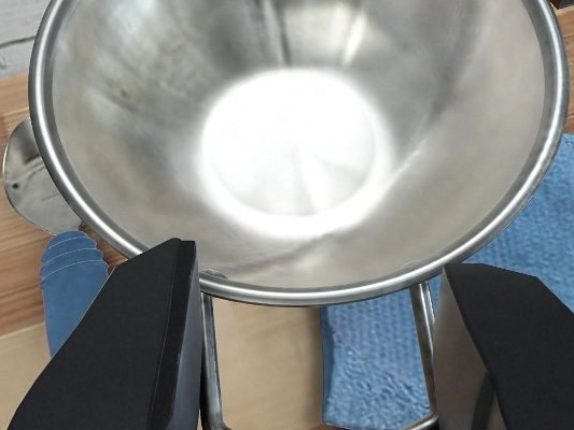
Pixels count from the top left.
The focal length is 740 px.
[request] Does the point at [353, 339] sit beyond the 90 mm mark from the camera? (yes/no)
[reply] Yes
[request] Camera distance of the point at [517, 249]?
[reply] 223 mm
[request] Depth estimate for the point at [512, 46], please.
[reply] 142 mm
[request] Can you estimate how far the point at [512, 46] is from the point at [517, 249]?
[reply] 96 mm
[request] Tell me the distance from the camera to the point at [326, 220].
[reply] 146 mm
[request] please estimate depth for the point at [371, 377]
[reply] 197 mm
[request] am i right that the point at [469, 361] is further from camera than the point at [213, 46]
(yes/no)
[reply] No
[request] What's the 3D distance the point at [469, 361] to the point at [371, 377]?
[reply] 115 mm
